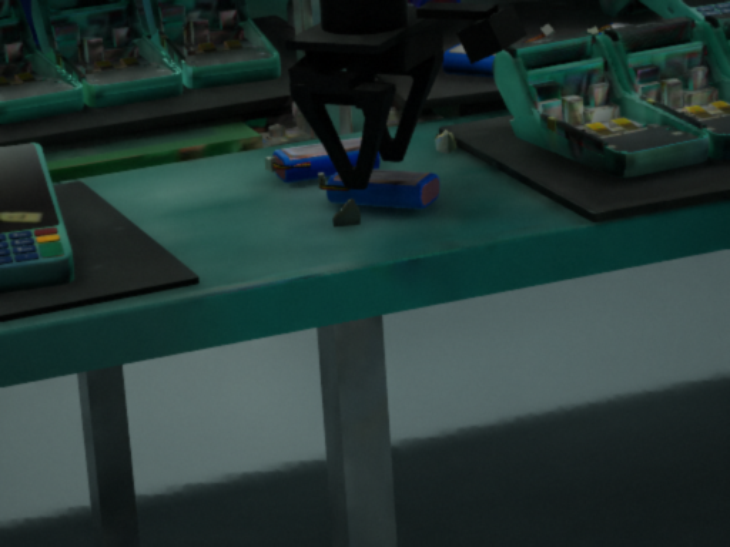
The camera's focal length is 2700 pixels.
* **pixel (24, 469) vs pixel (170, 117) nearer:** Pixel (170, 117)
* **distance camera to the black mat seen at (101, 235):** 1.7 meters
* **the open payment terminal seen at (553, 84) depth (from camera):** 1.9 meters
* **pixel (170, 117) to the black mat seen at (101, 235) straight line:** 0.2 meters
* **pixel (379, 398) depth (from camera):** 2.0 meters
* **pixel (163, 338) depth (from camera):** 1.6 meters
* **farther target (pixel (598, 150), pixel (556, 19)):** Pixel (556, 19)
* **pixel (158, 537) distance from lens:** 3.2 meters
